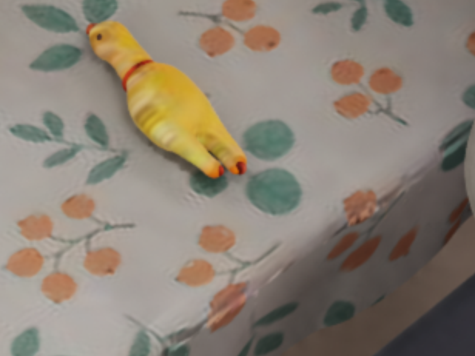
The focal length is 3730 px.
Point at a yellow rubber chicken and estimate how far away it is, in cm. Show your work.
Position in the image: (170, 116)
Edges: (137, 127), (187, 77)
Size in pixels = sqrt((187 - 137)^2 + (127 - 77)^2) = 71 px
Physical size: about 4.3 cm
Distance = focal length * physical size / size in pixels = 3730 * 4.3 / 71 = 225.9 cm
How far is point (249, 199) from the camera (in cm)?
222.7
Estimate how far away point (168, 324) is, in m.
2.170
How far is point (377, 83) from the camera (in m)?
2.283
